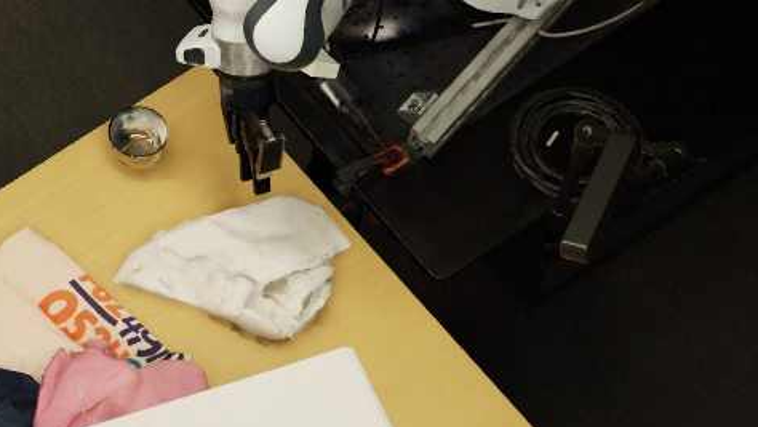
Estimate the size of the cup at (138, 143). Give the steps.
Real size ≈ 8.5 cm
Edge pixels: (138, 105), (138, 169)
Size in pixels = 169 - 105 = 64 px
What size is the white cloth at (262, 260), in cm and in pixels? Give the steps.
Real size ≈ 22.0 cm
Edge pixels: (172, 227), (330, 286)
Size in pixels = √((330 - 172)² + (286 - 227)²) = 169 px
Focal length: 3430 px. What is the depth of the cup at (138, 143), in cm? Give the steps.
Distance from the camera = focal length × real size / size in pixels = 3430 × 8.5 / 64 = 455.5 cm
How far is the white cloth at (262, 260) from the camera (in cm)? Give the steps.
Distance from the camera = focal length × real size / size in pixels = 3430 × 22.0 / 169 = 446.5 cm
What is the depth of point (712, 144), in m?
5.305
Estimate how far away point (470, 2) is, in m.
4.597
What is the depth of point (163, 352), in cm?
441.9
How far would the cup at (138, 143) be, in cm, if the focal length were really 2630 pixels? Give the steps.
Distance from the camera = focal length × real size / size in pixels = 2630 × 8.5 / 64 = 349.3 cm
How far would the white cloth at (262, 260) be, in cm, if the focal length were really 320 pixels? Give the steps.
Distance from the camera = focal length × real size / size in pixels = 320 × 22.0 / 169 = 41.7 cm
